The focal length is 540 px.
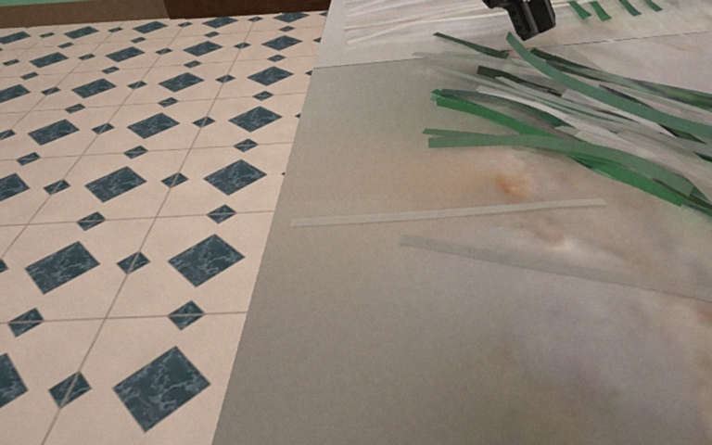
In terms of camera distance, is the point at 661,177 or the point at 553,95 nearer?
the point at 661,177

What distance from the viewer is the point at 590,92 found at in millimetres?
484

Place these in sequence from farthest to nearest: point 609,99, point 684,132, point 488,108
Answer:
point 488,108 > point 609,99 > point 684,132

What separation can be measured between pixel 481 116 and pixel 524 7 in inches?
5.71

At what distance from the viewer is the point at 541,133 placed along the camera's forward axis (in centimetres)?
47.0

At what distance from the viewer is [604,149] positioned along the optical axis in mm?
425

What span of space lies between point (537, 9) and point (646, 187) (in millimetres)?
275

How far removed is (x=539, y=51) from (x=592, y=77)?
0.075m

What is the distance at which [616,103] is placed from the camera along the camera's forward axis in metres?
0.463

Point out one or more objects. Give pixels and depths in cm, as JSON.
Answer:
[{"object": "white strip", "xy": [432, 213], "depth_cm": 41.6}, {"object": "long translucent strip", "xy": [590, 273], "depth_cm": 35.0}, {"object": "long green strip", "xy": [673, 94], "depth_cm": 46.8}]

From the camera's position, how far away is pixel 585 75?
532 mm

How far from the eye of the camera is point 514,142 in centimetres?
46.5

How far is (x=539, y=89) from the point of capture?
0.537m

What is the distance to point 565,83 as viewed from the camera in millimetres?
507

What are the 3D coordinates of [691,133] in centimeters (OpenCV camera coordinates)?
(26.4, -7.0, 42.2)

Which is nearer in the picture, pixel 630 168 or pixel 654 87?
pixel 630 168

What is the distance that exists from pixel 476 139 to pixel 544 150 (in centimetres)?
5.8

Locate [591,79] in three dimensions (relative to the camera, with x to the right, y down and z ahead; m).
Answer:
(0.231, -0.141, 0.527)
